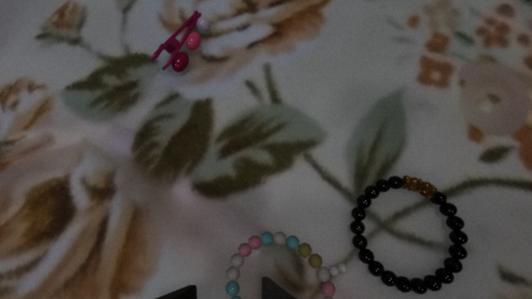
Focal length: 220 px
Euclidean distance to the pastel bead bracelet near [265, 240] from fingertips ... 3.7 cm.
depth of the pink hair clip near [181, 60] ... 14.9 cm.
the surface at [447, 224] distance (gripper tips) ... 12.4 cm.
L/R offset from the fingertips to the black bead bracelet near [425, 186] ... Right 10.6 cm.
gripper line to the black bead bracelet near [425, 186], vertical (wrist cam) ... Up 3.9 cm.
